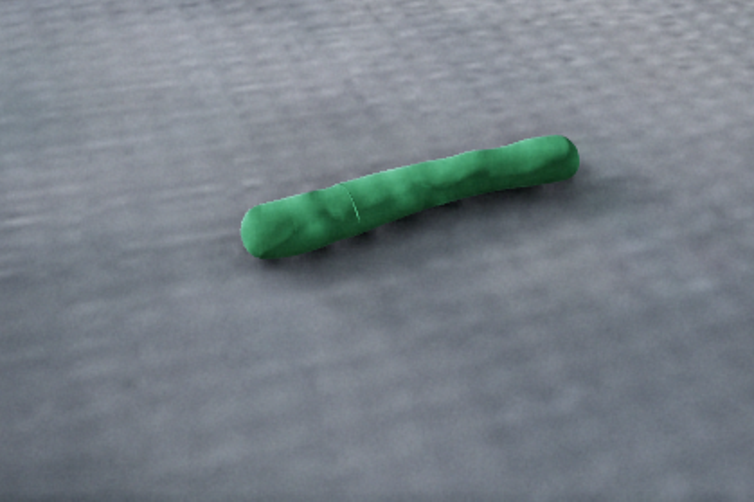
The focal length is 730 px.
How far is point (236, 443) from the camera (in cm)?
14.1
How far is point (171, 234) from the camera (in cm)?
17.7
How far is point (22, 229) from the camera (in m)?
0.177
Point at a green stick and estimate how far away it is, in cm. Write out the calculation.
Position in the image: (522, 162)
Opposite edges: (456, 155), (467, 197)
Span in pixels = √((467 - 456)² + (197 - 155)²) = 43 px
True span ≈ 1.1 cm
Distance from the camera = focal length · true span / span in pixels = 730 · 1.1 / 43 = 18.7 cm
